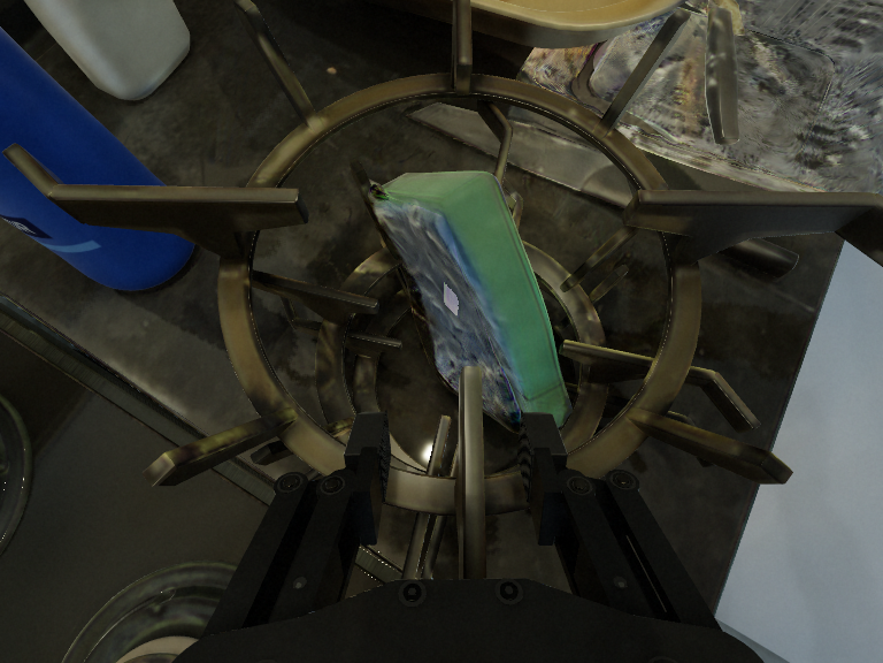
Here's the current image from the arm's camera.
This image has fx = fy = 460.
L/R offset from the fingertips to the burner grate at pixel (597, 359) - Right 5.7 cm
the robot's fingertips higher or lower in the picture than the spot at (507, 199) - Lower
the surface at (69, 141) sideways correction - Left 15.6 cm
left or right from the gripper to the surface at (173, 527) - Left
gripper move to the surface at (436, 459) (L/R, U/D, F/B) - Left 0.5 cm, down 2.8 cm and forward 1.7 cm
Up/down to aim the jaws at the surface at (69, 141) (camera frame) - Up
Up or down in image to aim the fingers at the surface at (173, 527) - Down
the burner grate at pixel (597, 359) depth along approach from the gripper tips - 4.8 cm
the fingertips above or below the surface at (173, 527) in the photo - Above
